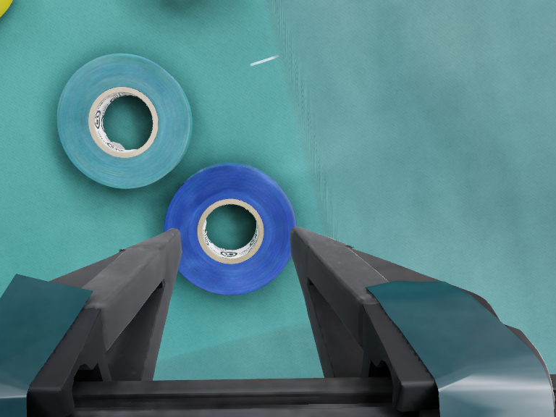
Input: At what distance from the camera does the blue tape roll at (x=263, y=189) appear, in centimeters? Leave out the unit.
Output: 26
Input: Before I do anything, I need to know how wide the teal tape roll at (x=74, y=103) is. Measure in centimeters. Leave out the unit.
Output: 7
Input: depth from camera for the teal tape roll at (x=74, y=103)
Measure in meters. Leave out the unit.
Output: 0.25
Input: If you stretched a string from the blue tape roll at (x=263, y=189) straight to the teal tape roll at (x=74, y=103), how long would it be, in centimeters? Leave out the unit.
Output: 11
